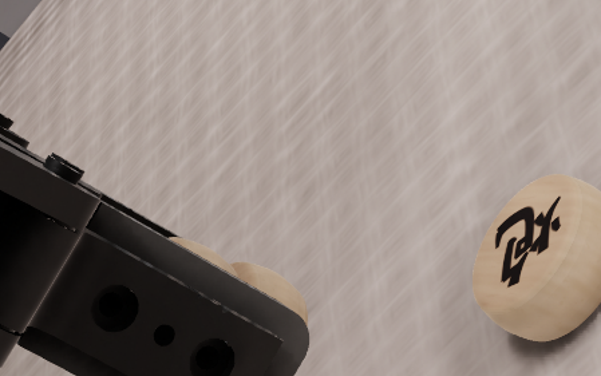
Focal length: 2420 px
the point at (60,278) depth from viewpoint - 31 cm.
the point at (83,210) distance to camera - 30 cm.
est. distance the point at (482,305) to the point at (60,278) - 7 cm.
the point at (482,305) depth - 35 cm.
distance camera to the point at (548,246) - 34 cm.
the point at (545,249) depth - 34 cm.
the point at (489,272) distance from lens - 35 cm.
